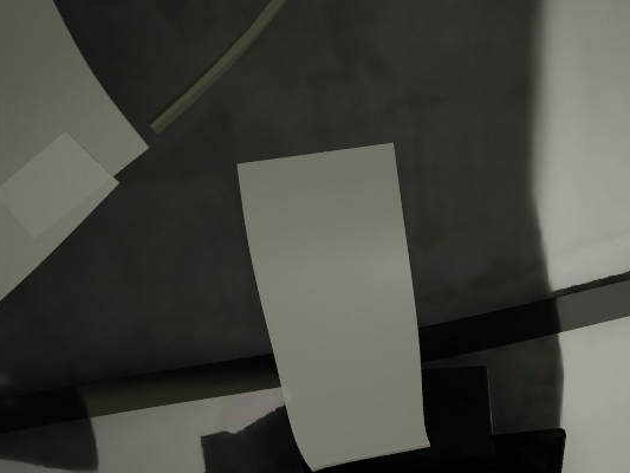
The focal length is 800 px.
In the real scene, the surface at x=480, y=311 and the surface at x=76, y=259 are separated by 53 mm, point to point.
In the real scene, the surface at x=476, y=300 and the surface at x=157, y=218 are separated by 42 mm, point to point.
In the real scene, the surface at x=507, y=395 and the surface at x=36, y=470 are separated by 68 mm, point to point.
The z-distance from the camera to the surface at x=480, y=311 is 105 mm.
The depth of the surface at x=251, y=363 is 107 mm.
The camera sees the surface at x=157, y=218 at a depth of 101 mm.
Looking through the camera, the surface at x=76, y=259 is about 104 mm away.
